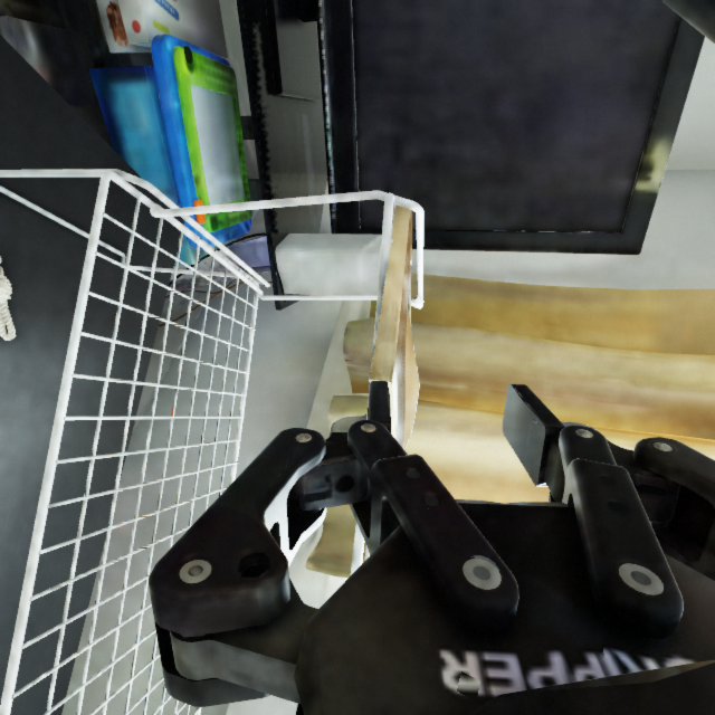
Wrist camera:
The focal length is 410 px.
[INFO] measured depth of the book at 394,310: 21.8 cm
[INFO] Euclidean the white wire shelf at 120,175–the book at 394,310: 22.3 cm
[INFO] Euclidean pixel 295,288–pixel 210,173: 26.3 cm
